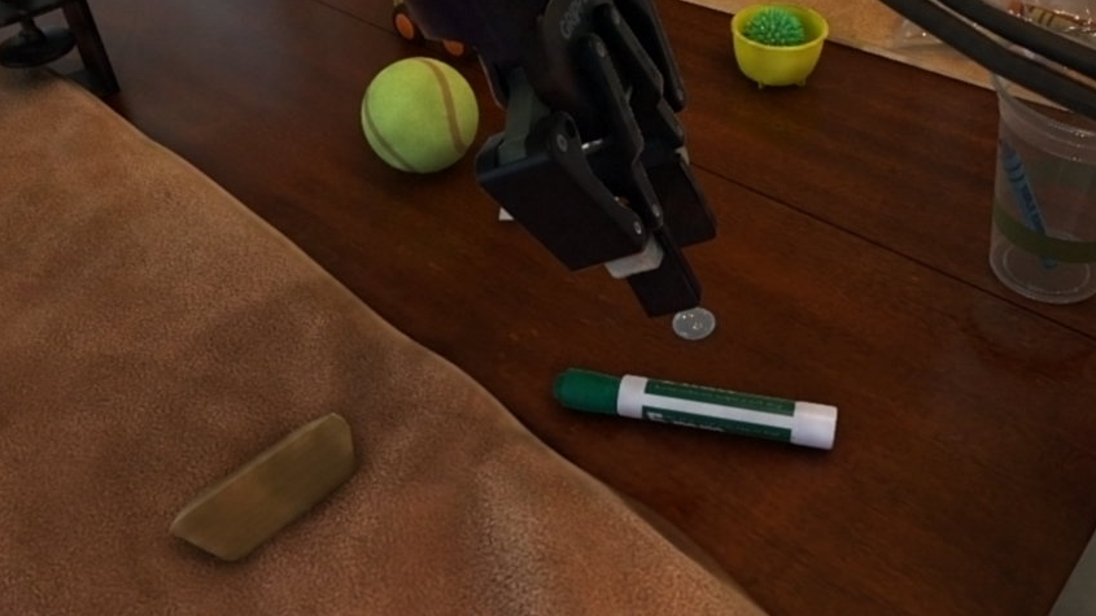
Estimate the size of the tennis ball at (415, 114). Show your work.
Physical size ~ 6.3 cm
Edge pixels: (361, 114), (478, 114)
Apparent size = 478 - 361 = 117 px
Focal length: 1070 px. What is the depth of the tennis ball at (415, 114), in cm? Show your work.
Distance from the camera = focal length * physical size / apparent size = 1070 * 6.3 / 117 = 57.6 cm
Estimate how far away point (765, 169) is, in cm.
60.3
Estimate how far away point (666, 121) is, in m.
0.39
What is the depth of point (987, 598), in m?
0.39
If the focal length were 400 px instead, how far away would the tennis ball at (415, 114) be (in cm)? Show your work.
Distance from the camera = focal length * physical size / apparent size = 400 * 6.3 / 117 = 21.5 cm
